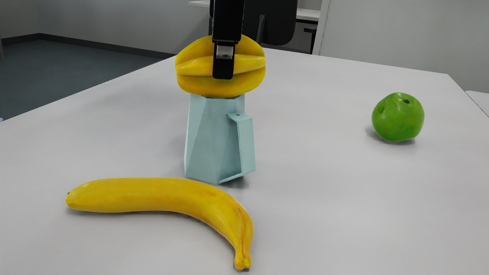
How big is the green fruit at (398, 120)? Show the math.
Real span ≈ 8.2 cm
Edge pixels: (398, 92), (398, 141)
Span in the image = 141 - 92 = 49 px
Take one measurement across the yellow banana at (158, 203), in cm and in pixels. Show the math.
Real span ≈ 16.9 cm
Edge pixels: (95, 180), (252, 237)
Span in the image = sqrt((252 - 95)^2 + (237 - 180)^2) = 167 px
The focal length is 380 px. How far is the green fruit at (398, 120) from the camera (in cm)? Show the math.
Distance from the camera = focal length * real span / span in the image = 380 * 8.2 / 49 = 63.6 cm
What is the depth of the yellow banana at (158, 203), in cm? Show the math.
Distance from the camera = focal length * real span / span in the image = 380 * 16.9 / 167 = 38.5 cm
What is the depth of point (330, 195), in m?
0.46
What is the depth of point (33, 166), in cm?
45.8
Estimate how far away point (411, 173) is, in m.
0.54
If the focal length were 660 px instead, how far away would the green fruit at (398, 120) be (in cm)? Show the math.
Distance from the camera = focal length * real span / span in the image = 660 * 8.2 / 49 = 110.4 cm
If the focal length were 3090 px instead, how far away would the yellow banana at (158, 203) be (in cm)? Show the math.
Distance from the camera = focal length * real span / span in the image = 3090 * 16.9 / 167 = 312.7 cm
